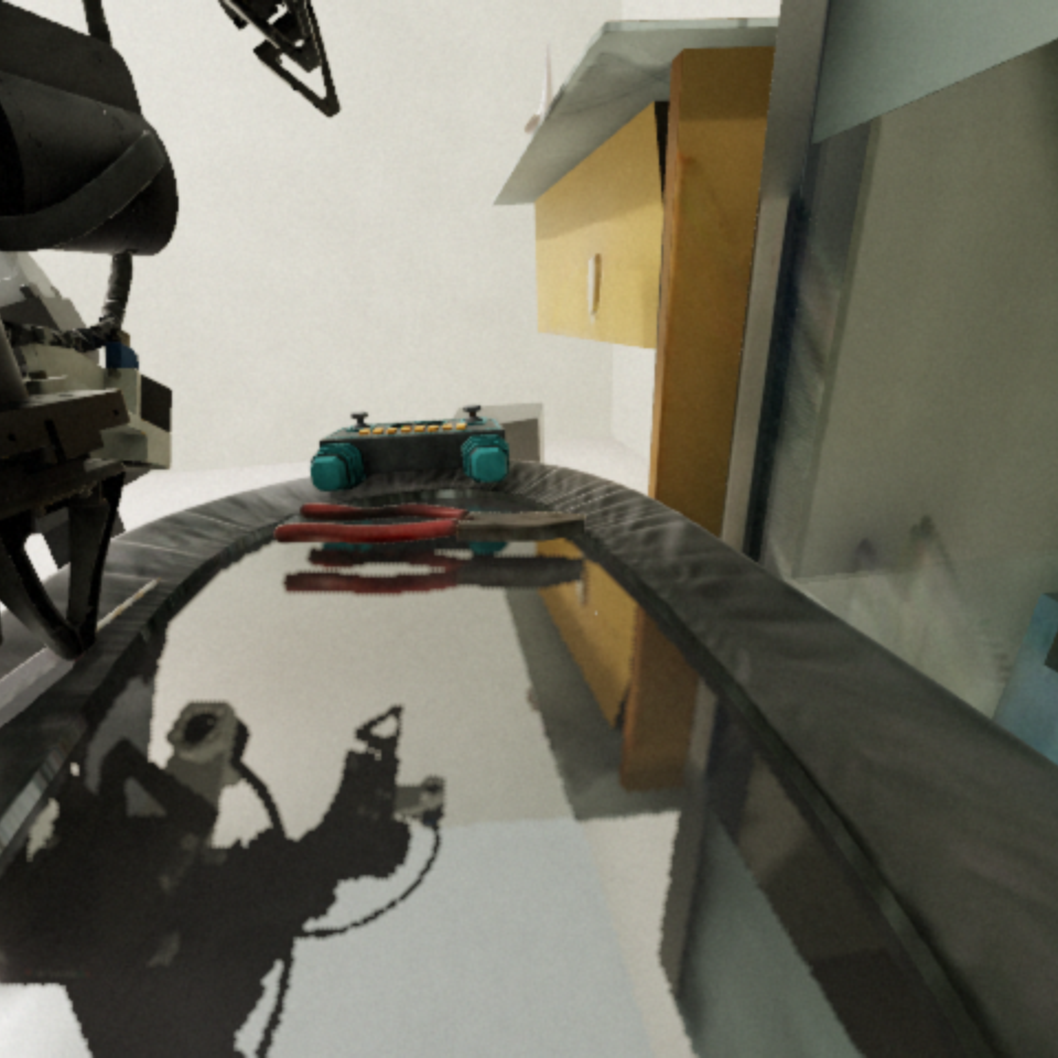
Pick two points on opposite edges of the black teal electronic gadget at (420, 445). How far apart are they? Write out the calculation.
True span ≈ 15.6 cm
Edge pixels: (315, 452), (506, 441)
Span in the image = √((506 − 315)² + (452 − 441)²) = 191 px
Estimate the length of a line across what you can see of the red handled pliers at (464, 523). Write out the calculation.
True span ≈ 18.7 cm
Edge pixels: (290, 523), (584, 523)
Span in the image = 584 − 290 = 294 px
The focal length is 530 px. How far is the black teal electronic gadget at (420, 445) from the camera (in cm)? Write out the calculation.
Depth = focal length × true span ÷ span in the image = 530 × 15.6 ÷ 191 = 43.3 cm
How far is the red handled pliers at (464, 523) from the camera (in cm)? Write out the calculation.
Depth = focal length × true span ÷ span in the image = 530 × 18.7 ÷ 294 = 33.7 cm
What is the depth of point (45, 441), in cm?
17.0
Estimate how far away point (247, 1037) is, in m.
0.116
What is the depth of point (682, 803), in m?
0.163
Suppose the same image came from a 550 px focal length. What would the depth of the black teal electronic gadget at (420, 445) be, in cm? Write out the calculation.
Depth = focal length × true span ÷ span in the image = 550 × 15.6 ÷ 191 = 44.9 cm
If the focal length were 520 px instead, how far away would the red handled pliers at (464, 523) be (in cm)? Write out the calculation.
Depth = focal length × true span ÷ span in the image = 520 × 18.7 ÷ 294 = 33.1 cm
